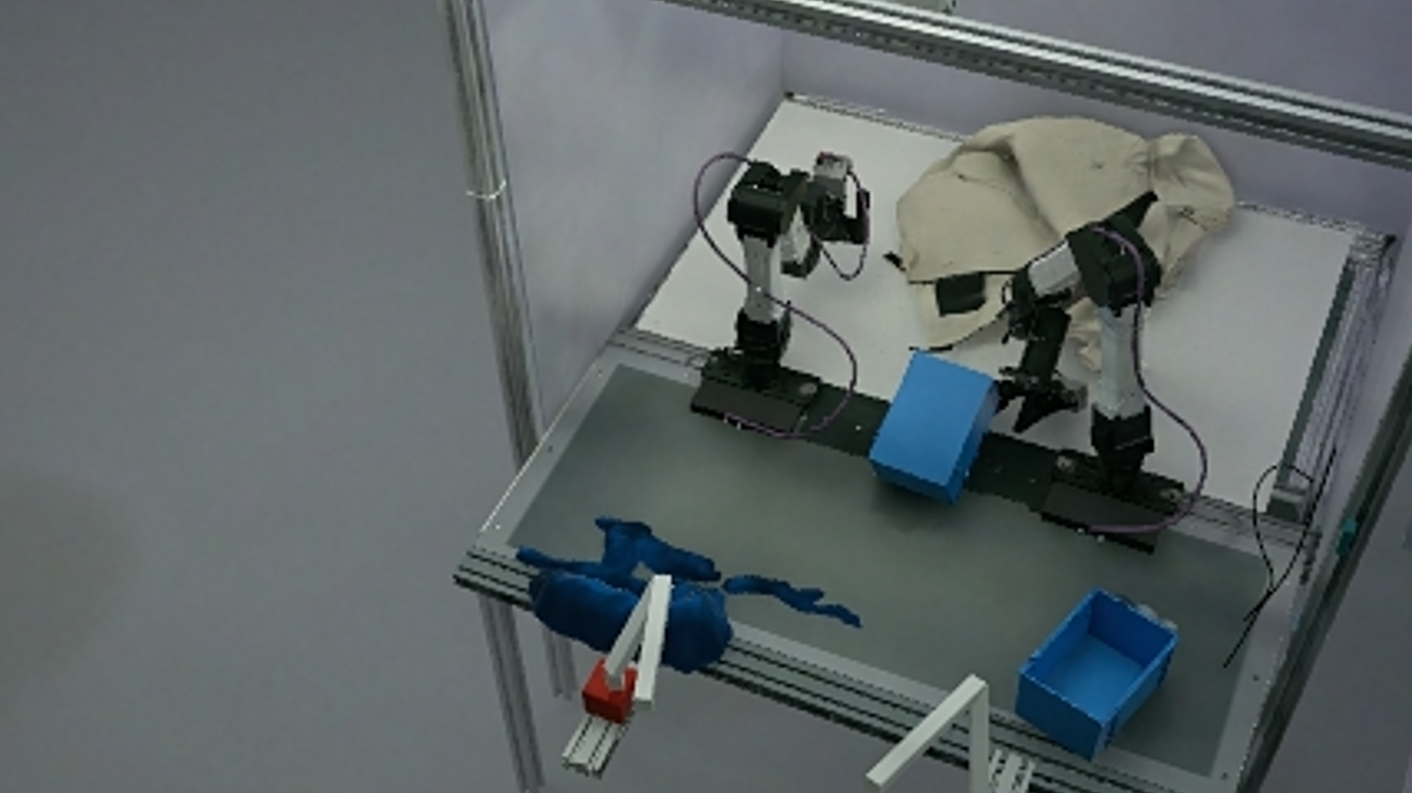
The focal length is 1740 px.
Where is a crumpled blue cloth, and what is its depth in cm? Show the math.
Pixel: (696, 616)
Opposite edges: (516, 561), (727, 614)
Size in pixels = √((727 − 516)² + (614 − 561)²) = 218 px
True size ≈ 35.5 cm
Depth = focal length × true size ÷ size in pixels = 1740 × 35.5 ÷ 218 = 283.3 cm
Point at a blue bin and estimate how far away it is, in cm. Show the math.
Pixel: (934, 421)
Opposite edges: (907, 488), (959, 366)
Size in pixels = √((959 − 907)² + (488 − 366)²) = 133 px
True size ≈ 20.7 cm
Depth = focal length × true size ÷ size in pixels = 1740 × 20.7 ÷ 133 = 270.8 cm
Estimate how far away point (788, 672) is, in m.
2.616
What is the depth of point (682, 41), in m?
2.972
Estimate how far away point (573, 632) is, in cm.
267.7
